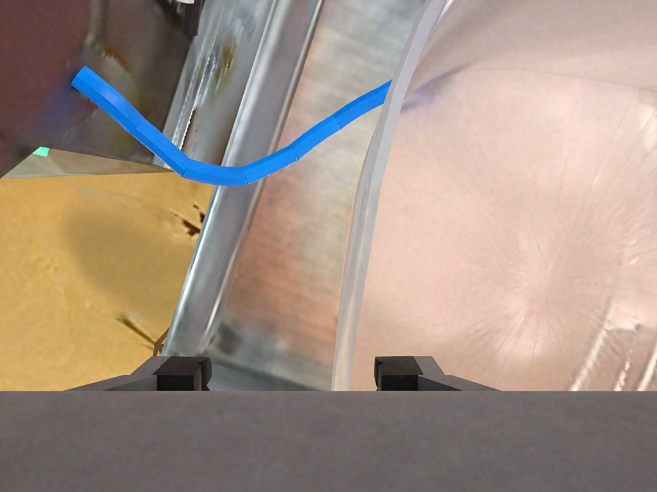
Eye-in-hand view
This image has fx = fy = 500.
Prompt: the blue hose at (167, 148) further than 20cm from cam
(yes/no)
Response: yes

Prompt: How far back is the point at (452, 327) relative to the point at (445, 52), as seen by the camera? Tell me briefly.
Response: Roughly 8.4cm.

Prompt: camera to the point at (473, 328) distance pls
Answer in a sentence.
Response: It's roughly 32.8cm from the lens.

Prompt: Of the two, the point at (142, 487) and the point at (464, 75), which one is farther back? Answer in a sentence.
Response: I'd go with the point at (464, 75).

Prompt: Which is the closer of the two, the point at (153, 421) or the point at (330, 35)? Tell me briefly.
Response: The point at (153, 421).

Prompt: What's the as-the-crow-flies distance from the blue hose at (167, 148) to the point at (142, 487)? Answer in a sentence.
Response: My estimate is 24.0cm.

